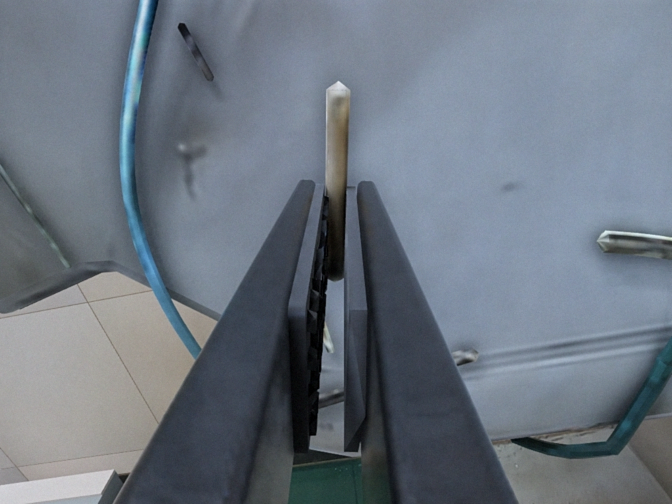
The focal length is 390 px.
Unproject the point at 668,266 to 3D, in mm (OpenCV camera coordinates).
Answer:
(114, 5, 133)

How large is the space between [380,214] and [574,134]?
8.4 cm

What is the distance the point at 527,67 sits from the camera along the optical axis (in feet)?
0.352

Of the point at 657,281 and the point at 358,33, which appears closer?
the point at 358,33

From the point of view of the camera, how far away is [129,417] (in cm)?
114.1

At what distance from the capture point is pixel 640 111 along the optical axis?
0.112m

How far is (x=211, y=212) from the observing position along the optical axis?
0.417 feet

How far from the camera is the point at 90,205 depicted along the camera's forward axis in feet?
0.415

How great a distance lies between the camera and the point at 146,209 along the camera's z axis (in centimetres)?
12.7

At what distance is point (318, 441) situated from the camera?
0.569 ft

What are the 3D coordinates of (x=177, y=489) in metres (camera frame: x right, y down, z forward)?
(-0.010, 0.015, 0.024)

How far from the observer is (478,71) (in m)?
0.108

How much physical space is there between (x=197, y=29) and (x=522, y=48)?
8.8 centimetres

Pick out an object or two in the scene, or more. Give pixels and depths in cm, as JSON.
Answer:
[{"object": "sheath scrap", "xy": [623, 243], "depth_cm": 12.4}, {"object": "long blue strip", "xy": [138, 68], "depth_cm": 10.3}, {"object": "teal cable", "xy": [623, 434], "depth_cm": 15.9}]

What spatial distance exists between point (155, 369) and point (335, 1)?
1.146 meters

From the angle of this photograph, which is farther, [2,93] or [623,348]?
[623,348]

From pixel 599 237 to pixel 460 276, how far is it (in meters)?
0.046

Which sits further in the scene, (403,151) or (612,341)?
(612,341)
